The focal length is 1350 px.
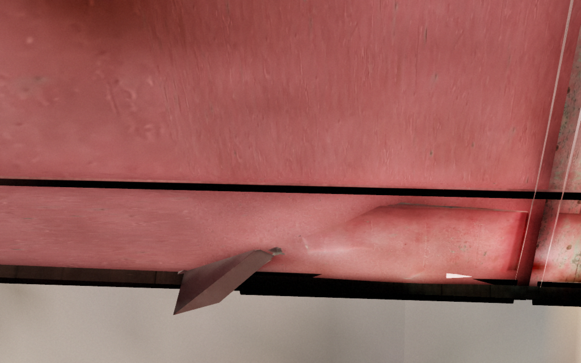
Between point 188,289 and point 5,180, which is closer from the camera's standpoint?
point 5,180

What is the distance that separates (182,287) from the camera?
15.035ft

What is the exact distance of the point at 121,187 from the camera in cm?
413.5

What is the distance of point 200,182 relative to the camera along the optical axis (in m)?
4.084

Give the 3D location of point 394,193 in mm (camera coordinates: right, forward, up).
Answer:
(312, 4056, -35)

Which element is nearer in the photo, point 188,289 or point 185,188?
point 185,188

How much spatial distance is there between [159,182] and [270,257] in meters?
0.564

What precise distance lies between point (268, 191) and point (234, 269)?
1.545 feet

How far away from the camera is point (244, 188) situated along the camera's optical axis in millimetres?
4091

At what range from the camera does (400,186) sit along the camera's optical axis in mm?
4033

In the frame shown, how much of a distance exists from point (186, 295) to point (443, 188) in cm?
103.0

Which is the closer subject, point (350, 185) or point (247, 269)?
point (350, 185)

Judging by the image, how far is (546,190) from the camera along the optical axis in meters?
3.995

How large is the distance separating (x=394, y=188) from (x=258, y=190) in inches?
16.26

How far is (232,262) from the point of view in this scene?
448.2 cm

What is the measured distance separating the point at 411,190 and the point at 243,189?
0.507 meters

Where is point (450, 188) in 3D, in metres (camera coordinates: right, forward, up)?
(0.475, 4.019, -0.021)

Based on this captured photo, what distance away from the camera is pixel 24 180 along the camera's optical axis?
413.4 centimetres

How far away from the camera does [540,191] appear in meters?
3.995

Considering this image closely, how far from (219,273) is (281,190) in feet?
1.763

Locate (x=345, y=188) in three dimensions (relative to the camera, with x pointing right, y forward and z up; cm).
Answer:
(16.4, 404.8, -2.0)
